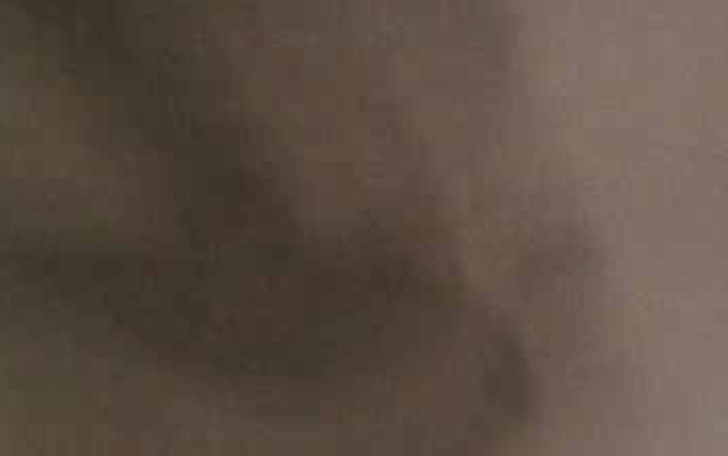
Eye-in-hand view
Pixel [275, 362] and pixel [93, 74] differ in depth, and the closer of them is pixel [93, 74].
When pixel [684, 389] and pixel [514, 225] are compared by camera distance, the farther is pixel [684, 389].
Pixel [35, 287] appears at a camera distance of 16.6 centimetres.
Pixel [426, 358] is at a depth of 18.7 centimetres.
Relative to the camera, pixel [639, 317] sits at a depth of 18.5 centimetres.
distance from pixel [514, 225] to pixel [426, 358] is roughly 3.8 centimetres
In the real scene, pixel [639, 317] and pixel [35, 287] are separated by 12.2 centimetres, point to point.
